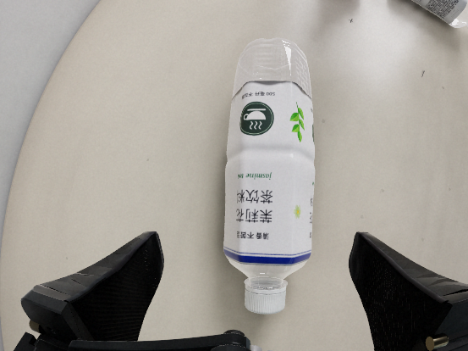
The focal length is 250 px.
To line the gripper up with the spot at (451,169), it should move 212 millimetres to the right and 18 millimetres up.
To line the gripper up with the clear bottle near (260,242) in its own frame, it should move 2 millimetres to the right and 15 millimetres down.
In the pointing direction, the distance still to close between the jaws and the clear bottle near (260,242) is 27 millimetres.
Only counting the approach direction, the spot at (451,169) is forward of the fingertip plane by 106 millimetres.
